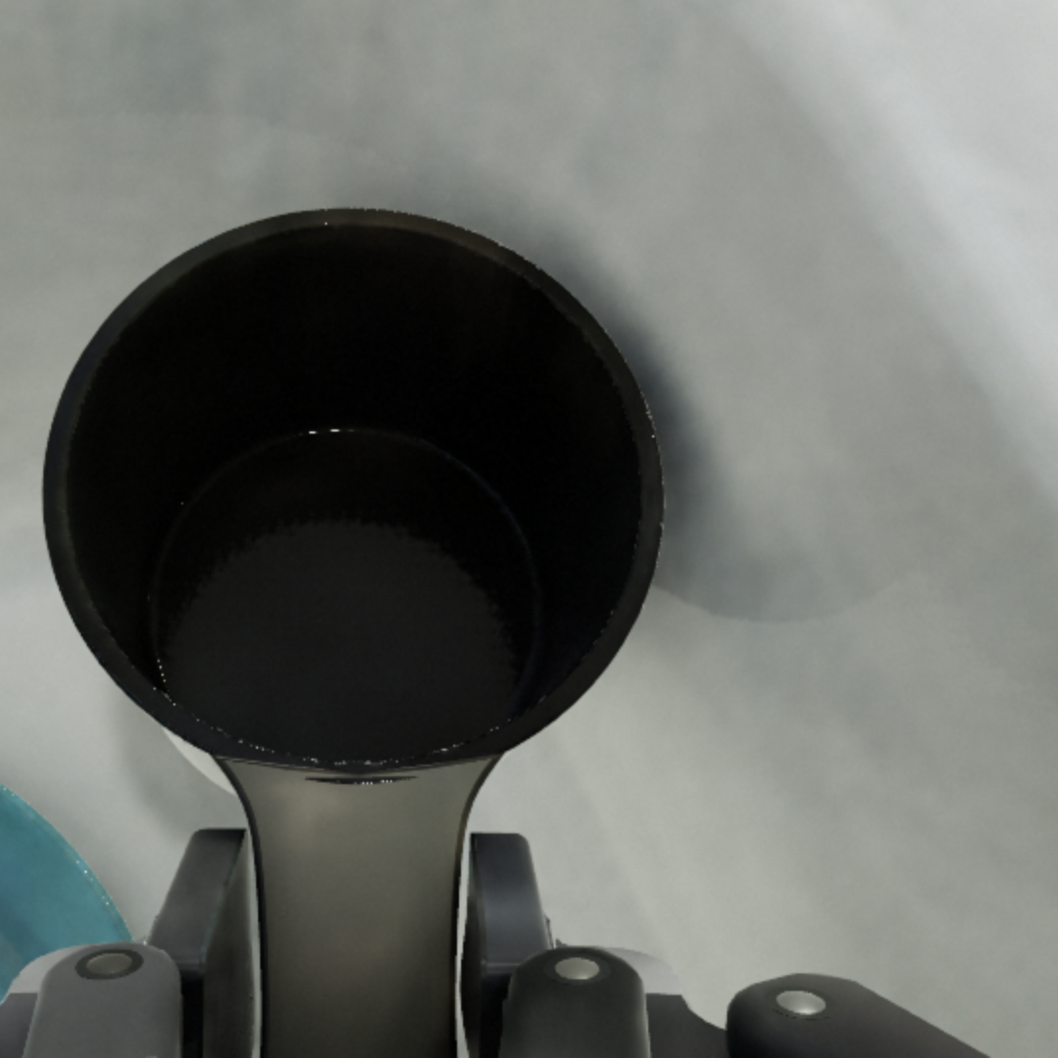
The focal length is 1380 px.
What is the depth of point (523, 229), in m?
0.20
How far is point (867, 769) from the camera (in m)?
0.17
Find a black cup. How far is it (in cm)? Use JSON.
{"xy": [330, 448], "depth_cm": 23.6}
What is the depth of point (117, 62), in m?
0.19
